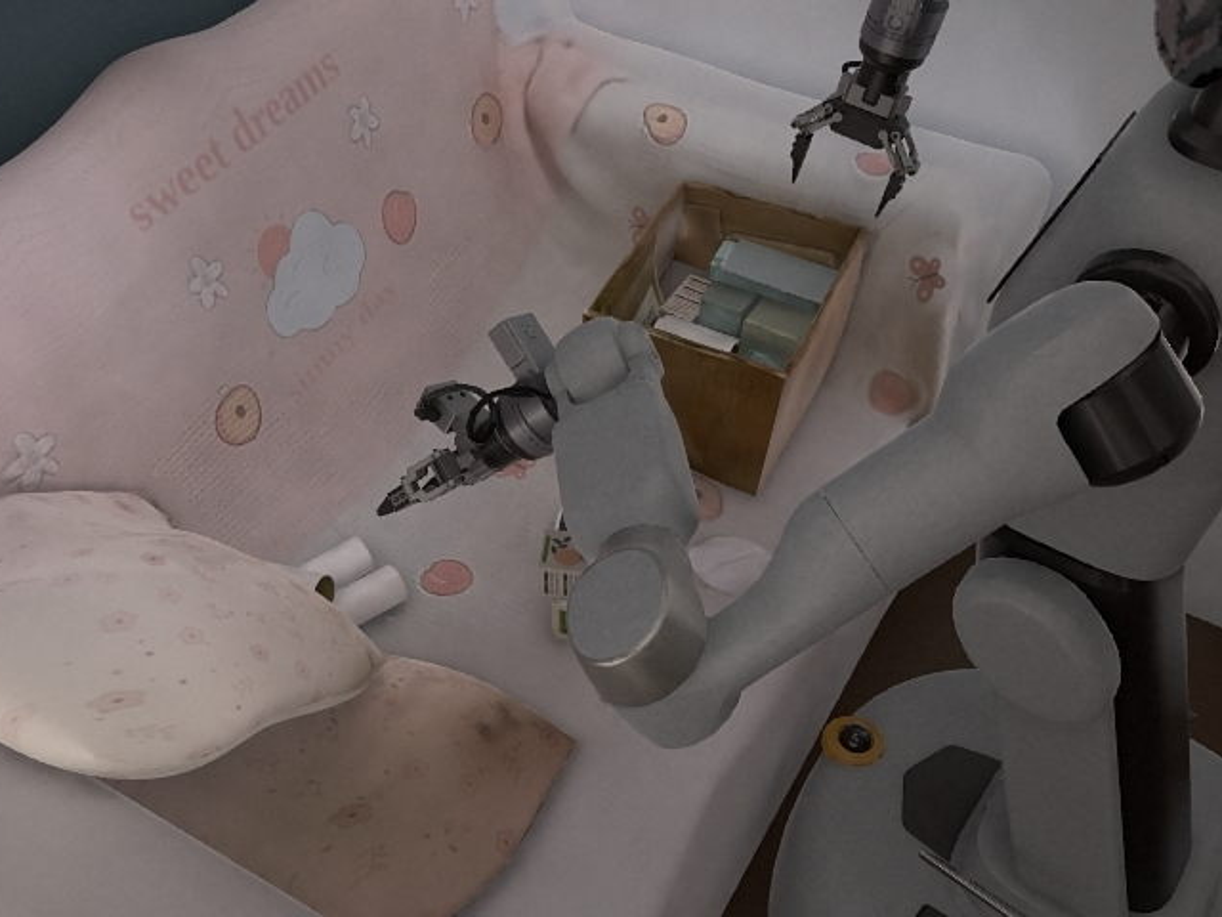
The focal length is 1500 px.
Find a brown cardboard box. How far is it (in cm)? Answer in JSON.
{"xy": [757, 421], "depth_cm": 170.5}
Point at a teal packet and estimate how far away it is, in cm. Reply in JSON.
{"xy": [728, 308], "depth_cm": 187.0}
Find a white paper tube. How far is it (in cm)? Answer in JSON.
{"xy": [361, 604], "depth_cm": 161.8}
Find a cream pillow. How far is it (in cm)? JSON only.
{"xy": [10, 625], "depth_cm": 125.1}
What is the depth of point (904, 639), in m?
2.17
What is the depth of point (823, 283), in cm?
185.5
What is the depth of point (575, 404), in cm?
131.2
